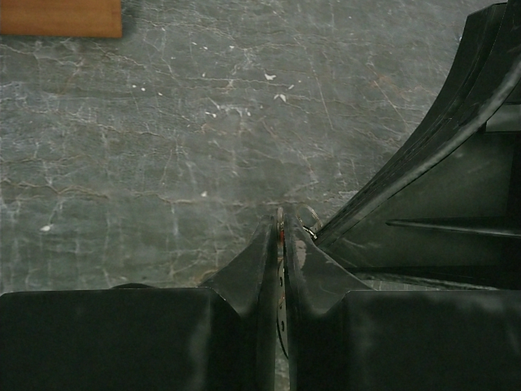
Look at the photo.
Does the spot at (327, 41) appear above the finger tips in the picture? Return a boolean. true
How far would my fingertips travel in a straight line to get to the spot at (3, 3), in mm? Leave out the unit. 265
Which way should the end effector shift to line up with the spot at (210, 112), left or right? left
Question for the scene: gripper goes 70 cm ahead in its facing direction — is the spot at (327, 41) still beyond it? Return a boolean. false
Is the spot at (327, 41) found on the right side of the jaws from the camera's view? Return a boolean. true
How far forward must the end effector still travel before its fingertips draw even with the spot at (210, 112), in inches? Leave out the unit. 6.4
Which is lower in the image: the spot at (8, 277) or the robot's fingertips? the spot at (8, 277)
